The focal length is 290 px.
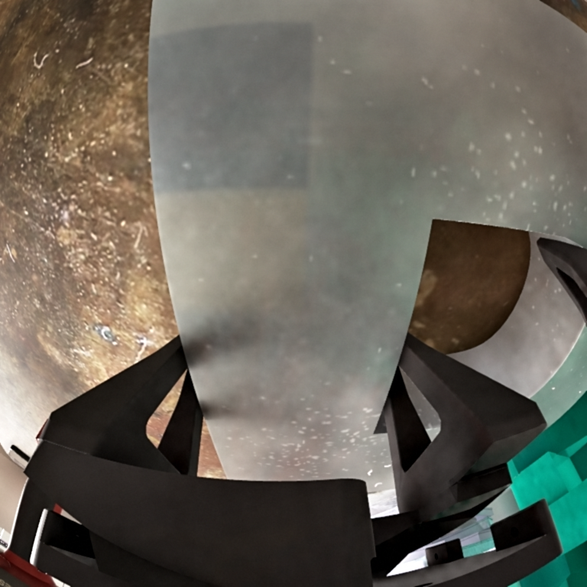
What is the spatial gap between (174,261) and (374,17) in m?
0.078

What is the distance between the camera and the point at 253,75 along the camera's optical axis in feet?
0.162

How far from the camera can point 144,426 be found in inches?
2.44

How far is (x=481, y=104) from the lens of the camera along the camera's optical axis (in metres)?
0.049

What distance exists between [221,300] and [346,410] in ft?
0.204

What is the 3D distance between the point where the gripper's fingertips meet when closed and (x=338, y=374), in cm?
3.5

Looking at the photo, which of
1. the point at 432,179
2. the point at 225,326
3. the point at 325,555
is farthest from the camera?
the point at 225,326

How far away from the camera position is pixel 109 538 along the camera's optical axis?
0.099 feet

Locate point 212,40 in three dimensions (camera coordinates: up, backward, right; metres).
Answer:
(0.055, -0.044, -0.018)

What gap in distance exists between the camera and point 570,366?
3.82 inches

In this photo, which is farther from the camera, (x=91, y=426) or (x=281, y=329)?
(x=281, y=329)

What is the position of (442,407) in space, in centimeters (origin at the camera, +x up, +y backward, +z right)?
(-2.9, -6.2, 3.7)

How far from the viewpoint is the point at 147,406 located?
0.210ft

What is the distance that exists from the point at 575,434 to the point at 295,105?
14.71 inches

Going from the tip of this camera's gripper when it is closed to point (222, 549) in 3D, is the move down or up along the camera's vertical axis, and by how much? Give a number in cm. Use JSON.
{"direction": "down", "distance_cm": 2.4}

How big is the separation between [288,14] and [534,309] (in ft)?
0.561

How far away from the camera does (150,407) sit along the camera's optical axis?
6.6 centimetres

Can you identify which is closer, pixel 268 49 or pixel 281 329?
pixel 268 49

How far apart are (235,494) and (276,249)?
54mm

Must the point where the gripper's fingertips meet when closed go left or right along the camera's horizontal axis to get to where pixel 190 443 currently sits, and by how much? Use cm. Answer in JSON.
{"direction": "left", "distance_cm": 3.7}

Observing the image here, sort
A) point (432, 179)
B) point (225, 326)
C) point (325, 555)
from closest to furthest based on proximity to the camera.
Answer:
point (325, 555)
point (432, 179)
point (225, 326)

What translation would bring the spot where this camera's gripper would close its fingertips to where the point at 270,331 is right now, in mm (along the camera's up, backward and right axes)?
(4, 38, -6)

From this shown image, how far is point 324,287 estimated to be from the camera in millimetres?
75

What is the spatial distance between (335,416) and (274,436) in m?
0.027

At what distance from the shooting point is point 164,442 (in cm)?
9.0

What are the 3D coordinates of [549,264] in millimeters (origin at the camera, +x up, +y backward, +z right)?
(13, -93, 114)

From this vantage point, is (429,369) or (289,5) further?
(429,369)
